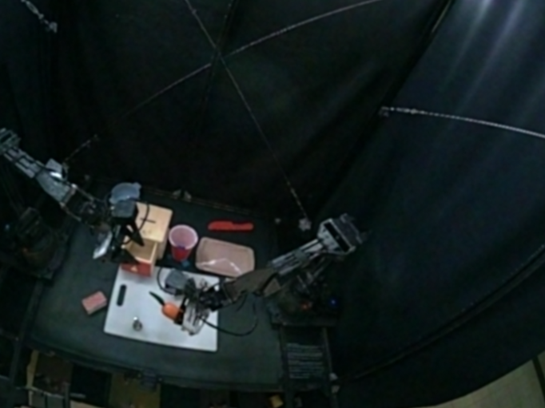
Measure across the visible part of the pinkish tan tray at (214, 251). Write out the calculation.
Physical span ≈ 22.7 cm
Edge pixels: (196, 252), (253, 265)
Apparent span = sqrt((253 - 196)^2 + (265 - 252)^2) = 58 px
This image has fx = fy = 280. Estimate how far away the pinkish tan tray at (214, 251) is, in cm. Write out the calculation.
Depth = focal length * physical span / apparent span = 280 * 22.7 / 58 = 109.6 cm
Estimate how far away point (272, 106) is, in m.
0.93
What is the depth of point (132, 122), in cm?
90.6
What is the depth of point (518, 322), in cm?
36.5
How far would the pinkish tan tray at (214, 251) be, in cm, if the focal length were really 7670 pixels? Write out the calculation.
Depth = focal length * physical span / apparent span = 7670 * 22.7 / 58 = 3001.9 cm
